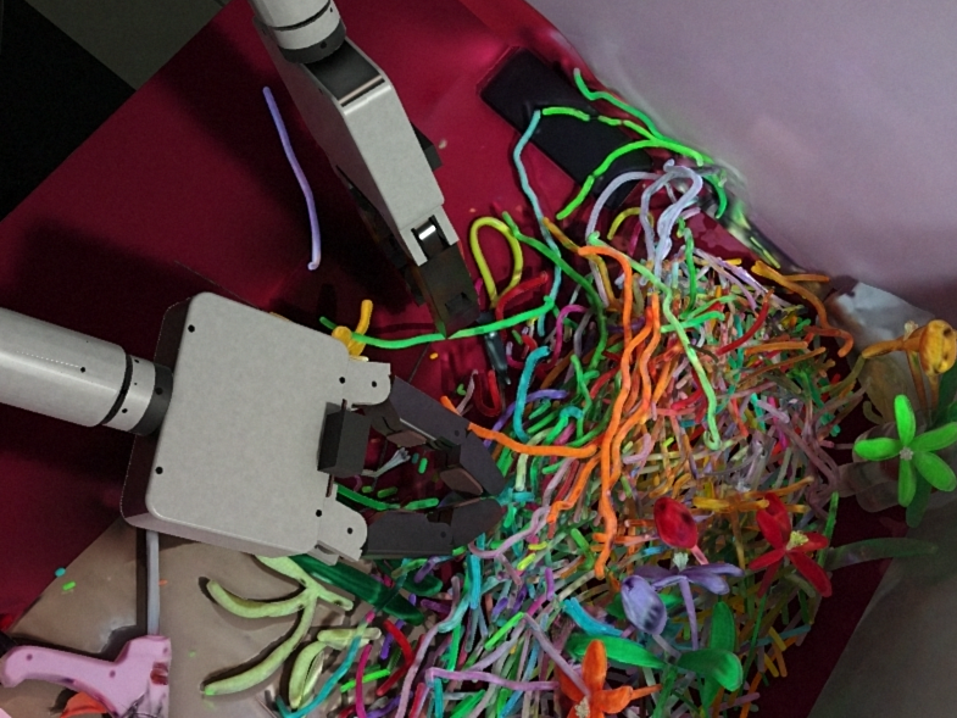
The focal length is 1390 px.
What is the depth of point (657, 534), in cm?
116.1
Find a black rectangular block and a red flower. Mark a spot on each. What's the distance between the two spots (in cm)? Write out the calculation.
Black rectangular block: pixel (572, 138), depth ≈ 131.3 cm
Red flower: pixel (775, 523), depth ≈ 112.8 cm
Difference across the image ≈ 37.1 cm
Depth difference = 131.3 - 112.8 = 18.5 cm
Total distance = √(difference across the image² + depth difference²) = √(37.1² + 18.5²) = 41.5 cm
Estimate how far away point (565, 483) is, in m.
1.113
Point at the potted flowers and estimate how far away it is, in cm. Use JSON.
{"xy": [916, 482], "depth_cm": 117.3}
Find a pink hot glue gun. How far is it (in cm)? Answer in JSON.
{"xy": [100, 688], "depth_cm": 98.7}
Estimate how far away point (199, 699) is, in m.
1.035
